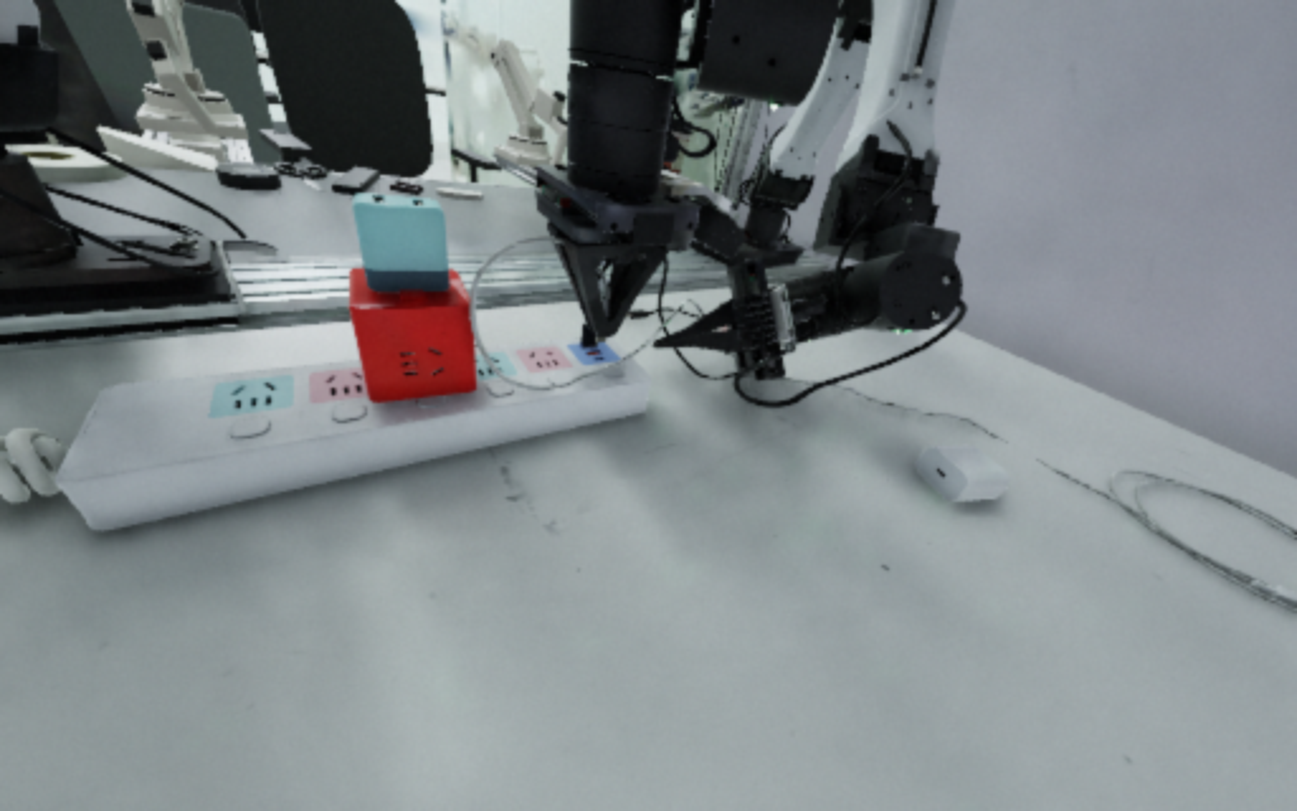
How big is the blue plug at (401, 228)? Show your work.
True size ~ 4.7 cm
Opposite edges: (401, 195), (401, 288)
Size in pixels = 288 - 195 = 93 px
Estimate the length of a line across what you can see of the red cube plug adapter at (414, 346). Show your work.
True size ~ 6.3 cm
Opposite edges: (408, 289), (420, 397)
Size in pixels = sqrt((420 - 408)**2 + (397 - 289)**2) = 109 px
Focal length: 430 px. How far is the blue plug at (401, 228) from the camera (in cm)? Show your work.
Depth = focal length * true size / size in pixels = 430 * 4.7 / 93 = 21.7 cm
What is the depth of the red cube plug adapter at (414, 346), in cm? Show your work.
Depth = focal length * true size / size in pixels = 430 * 6.3 / 109 = 24.9 cm
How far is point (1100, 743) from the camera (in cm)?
19.9
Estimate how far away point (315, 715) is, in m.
0.156
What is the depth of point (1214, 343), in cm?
50.5
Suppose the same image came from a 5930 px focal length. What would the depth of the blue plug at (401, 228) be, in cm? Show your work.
Depth = focal length * true size / size in pixels = 5930 * 4.7 / 93 = 299.7 cm
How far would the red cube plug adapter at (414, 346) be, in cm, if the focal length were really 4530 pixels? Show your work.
Depth = focal length * true size / size in pixels = 4530 * 6.3 / 109 = 261.8 cm
